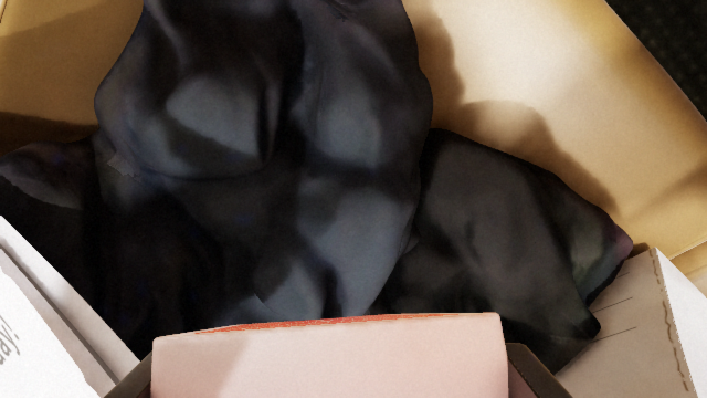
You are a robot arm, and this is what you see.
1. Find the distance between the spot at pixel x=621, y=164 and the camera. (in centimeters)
42.2
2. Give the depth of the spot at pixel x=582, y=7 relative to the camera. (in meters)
0.387
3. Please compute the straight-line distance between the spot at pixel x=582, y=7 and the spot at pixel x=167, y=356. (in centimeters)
45.4
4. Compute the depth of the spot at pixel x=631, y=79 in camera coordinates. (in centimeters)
39.7
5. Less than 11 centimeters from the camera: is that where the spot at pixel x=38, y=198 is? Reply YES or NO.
NO
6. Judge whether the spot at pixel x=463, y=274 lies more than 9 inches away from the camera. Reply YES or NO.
YES
